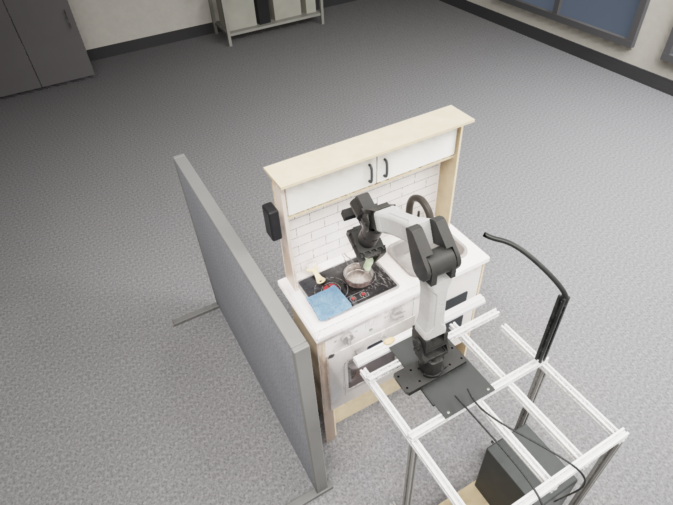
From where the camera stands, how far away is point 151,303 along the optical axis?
2.49 meters

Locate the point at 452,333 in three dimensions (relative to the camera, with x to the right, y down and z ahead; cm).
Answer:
(33.9, 23.5, 149.0)

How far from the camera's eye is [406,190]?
172.7cm

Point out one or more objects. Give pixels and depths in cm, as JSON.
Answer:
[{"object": "blue folded cloth", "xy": [324, 301], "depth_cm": 158.5}, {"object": "silver metal pan", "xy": [356, 279], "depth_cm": 165.7}]

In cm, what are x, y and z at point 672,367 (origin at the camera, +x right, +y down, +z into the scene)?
(138.2, 47.3, 210.6)

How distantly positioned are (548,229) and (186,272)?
6.349 ft

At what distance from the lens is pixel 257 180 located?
322.7cm

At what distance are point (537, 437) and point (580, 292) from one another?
110.0cm

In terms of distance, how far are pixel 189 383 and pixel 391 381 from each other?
33.39 inches

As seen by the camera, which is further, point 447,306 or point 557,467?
point 447,306

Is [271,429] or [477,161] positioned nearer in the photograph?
[271,429]

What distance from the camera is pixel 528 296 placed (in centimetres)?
242.2

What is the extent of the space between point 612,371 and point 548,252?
72.2cm

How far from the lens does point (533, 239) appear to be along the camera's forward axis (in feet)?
8.89

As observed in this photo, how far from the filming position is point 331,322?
60.49 inches

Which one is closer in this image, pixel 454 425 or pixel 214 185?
pixel 454 425

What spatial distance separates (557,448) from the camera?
187.7 cm

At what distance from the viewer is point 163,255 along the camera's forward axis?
2.74 meters
